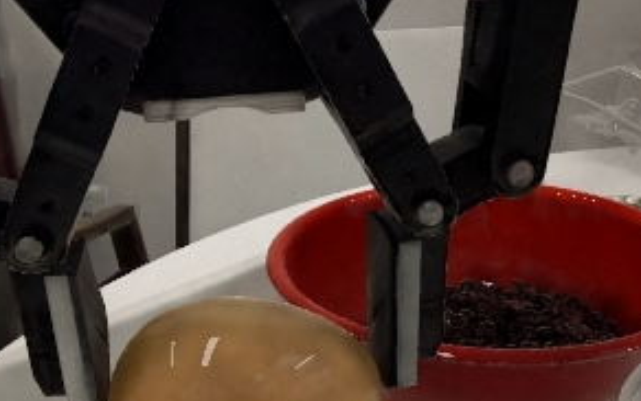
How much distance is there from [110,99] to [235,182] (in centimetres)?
99.0

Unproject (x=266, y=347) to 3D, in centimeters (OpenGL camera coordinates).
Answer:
(-1.1, -3.1, -15.9)

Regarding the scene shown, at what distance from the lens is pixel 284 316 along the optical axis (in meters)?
0.168

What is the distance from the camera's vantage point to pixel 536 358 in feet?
0.749

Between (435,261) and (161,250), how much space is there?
123.3cm

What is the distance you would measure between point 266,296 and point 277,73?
0.239 m

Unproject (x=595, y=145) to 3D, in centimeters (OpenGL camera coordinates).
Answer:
(38.9, 7.5, -115.0)

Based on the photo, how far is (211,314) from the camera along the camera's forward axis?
164 millimetres

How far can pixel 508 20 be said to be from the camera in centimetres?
15.2

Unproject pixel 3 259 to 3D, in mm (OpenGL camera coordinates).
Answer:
(-62, -12, -147)

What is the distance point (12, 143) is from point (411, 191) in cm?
126.4

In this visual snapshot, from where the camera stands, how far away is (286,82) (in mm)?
148

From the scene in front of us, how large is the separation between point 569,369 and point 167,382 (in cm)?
13.6

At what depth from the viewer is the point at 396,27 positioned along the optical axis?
3.768ft

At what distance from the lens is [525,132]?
15.7 cm

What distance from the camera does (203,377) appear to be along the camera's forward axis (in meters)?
0.154

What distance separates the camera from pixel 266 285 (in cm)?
37.5

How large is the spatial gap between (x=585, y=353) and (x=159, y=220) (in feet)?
3.824
